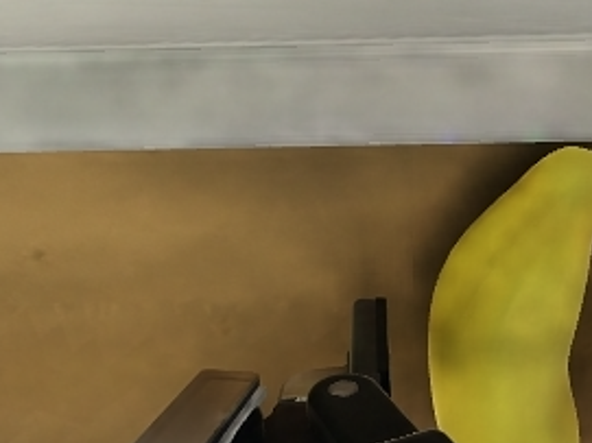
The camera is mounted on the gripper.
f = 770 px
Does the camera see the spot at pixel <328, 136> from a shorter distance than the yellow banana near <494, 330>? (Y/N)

Y

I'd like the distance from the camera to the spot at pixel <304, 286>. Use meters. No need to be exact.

0.18

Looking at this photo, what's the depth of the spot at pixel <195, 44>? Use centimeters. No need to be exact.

9

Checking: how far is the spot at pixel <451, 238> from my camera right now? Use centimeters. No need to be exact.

17

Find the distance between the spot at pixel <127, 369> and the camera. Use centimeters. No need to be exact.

20

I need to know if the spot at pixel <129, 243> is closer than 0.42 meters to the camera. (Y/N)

Y

